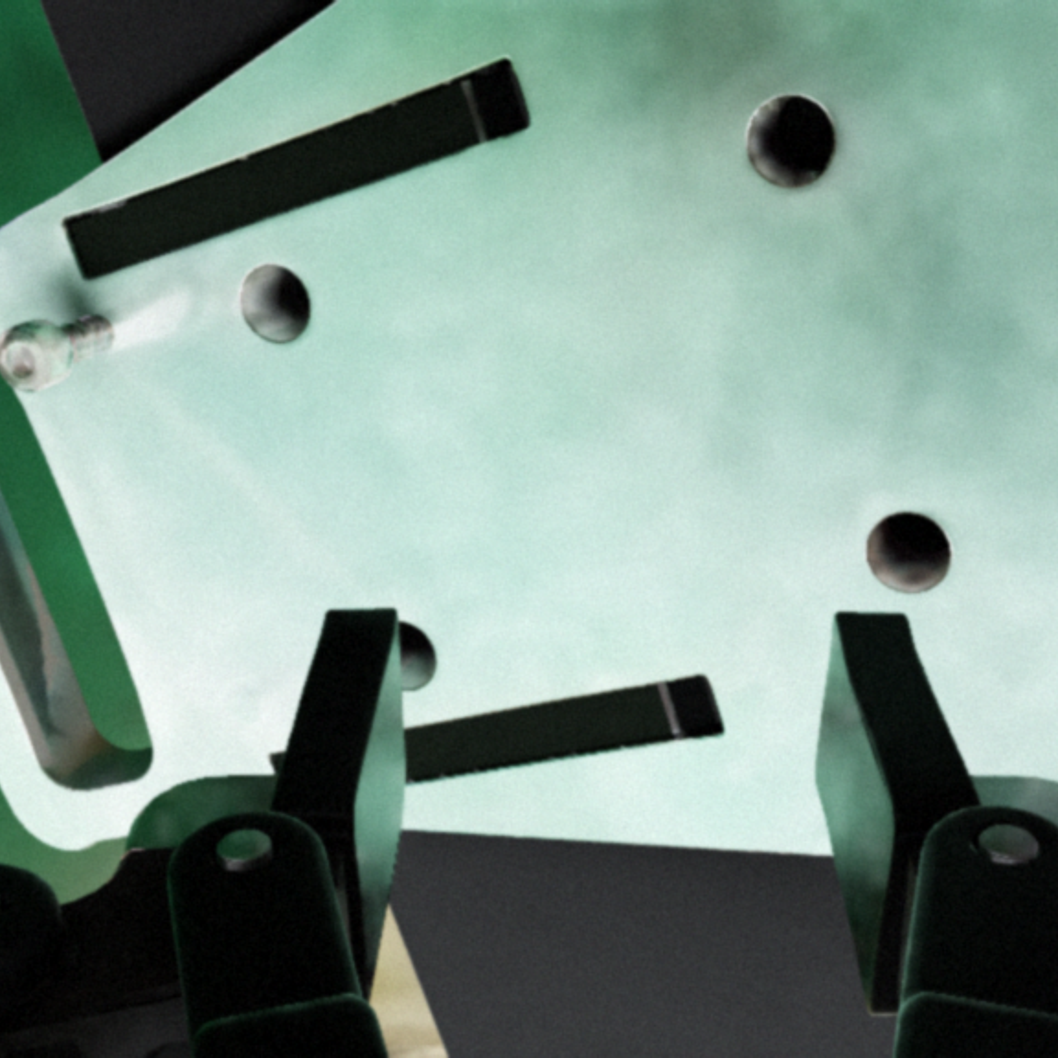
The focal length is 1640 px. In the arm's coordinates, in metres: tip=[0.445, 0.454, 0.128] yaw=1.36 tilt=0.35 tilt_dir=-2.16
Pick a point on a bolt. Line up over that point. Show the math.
Bolt: pixel (33, 342)
Where the gripper would land: (823, 409)
Gap right in the picture ≈ -0.136 m
Gap up in the picture ≈ 0.007 m
Picture right, in the arm's axes = (cos(yaw), sin(yaw)) = (cos(1.36), sin(1.36)) = (0.209, 0.978)
Picture up, in the arm's axes = (-sin(yaw), cos(yaw)) = (-0.978, 0.209)
Move = gap right × picture right + gap up × picture up = -0.136 × (0.209, 0.978) + 0.007 × (-0.978, 0.209) = (-0.035, -0.132) m
Goal = tip + move = (0.445, 0.454) + (-0.035, -0.132) = (0.410, 0.322) m
Distance to move = √((-0.035)² + (-0.132)²) = 0.137 m
Lined up before moving (within 0.02 m)? 0.137 ≥ 0.02, so no
